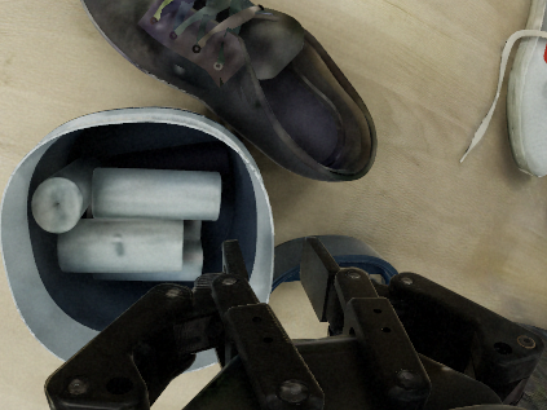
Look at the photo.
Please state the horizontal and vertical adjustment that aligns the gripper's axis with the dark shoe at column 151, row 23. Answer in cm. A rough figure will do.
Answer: left 6 and up 11
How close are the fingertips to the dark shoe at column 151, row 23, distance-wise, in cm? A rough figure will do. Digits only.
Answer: 15
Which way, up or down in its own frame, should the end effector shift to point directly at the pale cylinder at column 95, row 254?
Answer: down
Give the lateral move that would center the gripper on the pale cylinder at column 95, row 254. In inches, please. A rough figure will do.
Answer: left 4
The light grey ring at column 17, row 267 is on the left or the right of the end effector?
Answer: left
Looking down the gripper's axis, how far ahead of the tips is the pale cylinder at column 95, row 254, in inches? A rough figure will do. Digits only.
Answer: 2
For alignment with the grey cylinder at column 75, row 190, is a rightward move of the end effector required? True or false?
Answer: False.
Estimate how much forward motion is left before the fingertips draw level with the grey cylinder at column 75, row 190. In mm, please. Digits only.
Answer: 39
